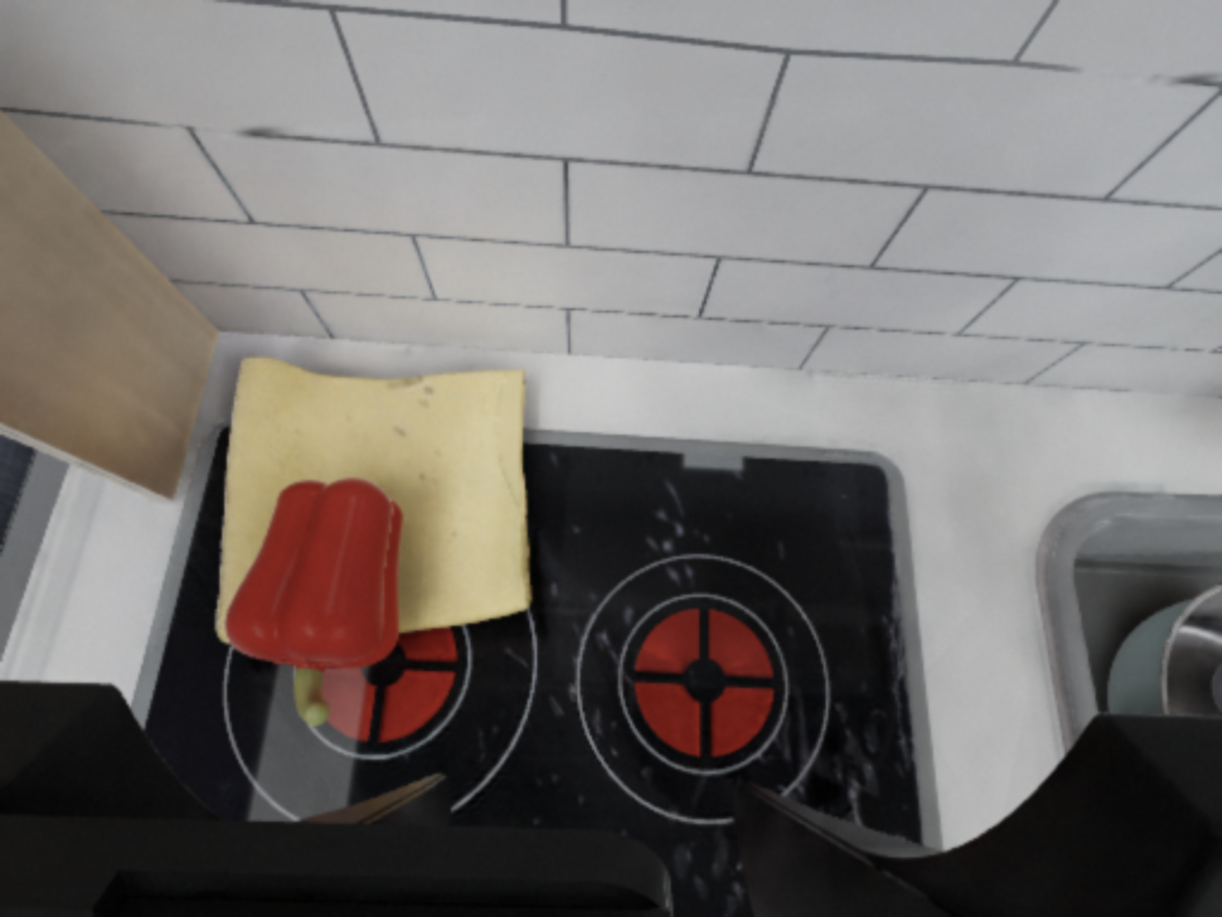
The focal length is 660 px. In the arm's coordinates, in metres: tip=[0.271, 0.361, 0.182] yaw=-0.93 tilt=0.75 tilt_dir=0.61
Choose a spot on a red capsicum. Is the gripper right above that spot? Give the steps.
Red capsicum: pixel (352, 545)
Spot straight below the gripper: (586, 756)
Offset right in the image ~ -0.074 m
Offset up in the image ~ 0.061 m
Image right, in the arm's axes = (cos(yaw), sin(yaw)) = (cos(-0.93), sin(-0.93)) = (0.598, -0.802)
Image up, in the arm's axes = (-sin(yaw), cos(yaw)) = (0.802, 0.598)
Move = offset right * image right + offset up * image up = -0.074 * (0.598, -0.802) + 0.061 * (0.802, 0.598) = (0.005, 0.096) m
Target = tip + move = (0.271, 0.361) + (0.005, 0.096) = (0.276, 0.457) m
Length of the move = sqrt(0.005**2 + 0.096**2) = 0.096 m
Lined up (within 0.02 m)? 0.096 >= 0.02, so no
